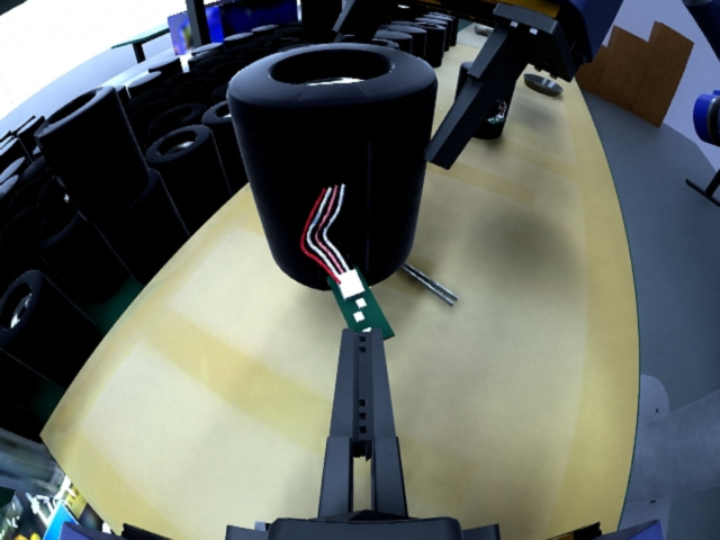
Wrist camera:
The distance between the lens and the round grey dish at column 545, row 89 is 61cm.
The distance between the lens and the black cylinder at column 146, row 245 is 28cm.
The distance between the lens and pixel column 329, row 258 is 16cm.
